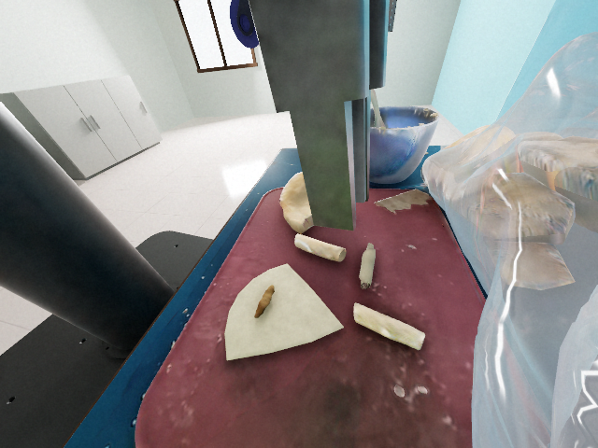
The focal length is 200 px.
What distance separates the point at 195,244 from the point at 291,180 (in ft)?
2.028

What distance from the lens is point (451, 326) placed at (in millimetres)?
123

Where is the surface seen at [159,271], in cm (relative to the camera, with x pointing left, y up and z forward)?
(44.4, -15.0, 64.9)

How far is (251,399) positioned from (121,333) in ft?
1.594

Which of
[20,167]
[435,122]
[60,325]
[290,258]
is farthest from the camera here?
[60,325]

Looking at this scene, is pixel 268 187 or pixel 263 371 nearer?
pixel 263 371

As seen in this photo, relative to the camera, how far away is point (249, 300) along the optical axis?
0.484 feet

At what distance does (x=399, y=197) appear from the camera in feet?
0.738

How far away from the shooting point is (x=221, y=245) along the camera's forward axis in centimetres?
20.5

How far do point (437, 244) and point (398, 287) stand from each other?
6.0cm

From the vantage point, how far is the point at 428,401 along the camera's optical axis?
99 mm

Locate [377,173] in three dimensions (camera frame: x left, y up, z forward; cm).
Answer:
(-9.5, 6.1, 24.6)

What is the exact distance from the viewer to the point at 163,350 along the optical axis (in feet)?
0.441

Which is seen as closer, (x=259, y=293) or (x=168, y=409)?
(x=168, y=409)

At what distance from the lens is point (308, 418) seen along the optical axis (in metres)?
0.099

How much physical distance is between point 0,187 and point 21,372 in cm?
51.4

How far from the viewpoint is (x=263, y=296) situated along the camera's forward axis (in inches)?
5.68
